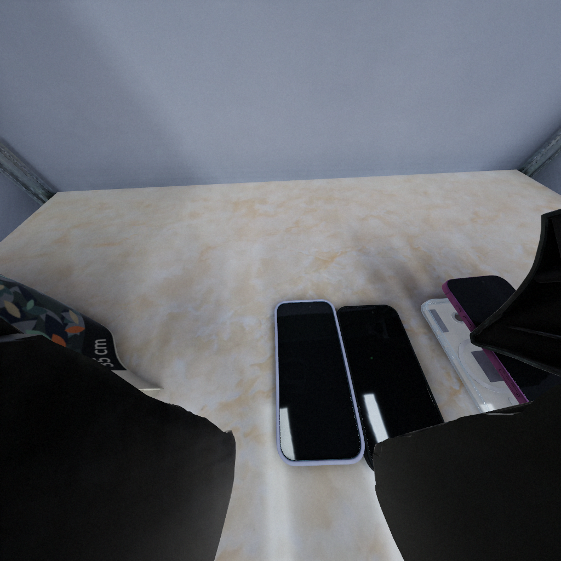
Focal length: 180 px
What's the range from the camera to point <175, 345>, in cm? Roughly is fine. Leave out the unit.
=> 21
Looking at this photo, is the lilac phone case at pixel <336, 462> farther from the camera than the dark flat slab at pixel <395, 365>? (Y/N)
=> N
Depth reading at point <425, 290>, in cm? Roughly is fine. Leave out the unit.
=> 25
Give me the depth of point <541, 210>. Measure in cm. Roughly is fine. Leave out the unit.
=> 35
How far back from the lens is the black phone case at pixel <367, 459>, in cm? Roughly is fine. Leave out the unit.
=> 15
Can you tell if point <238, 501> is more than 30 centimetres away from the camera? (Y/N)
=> N
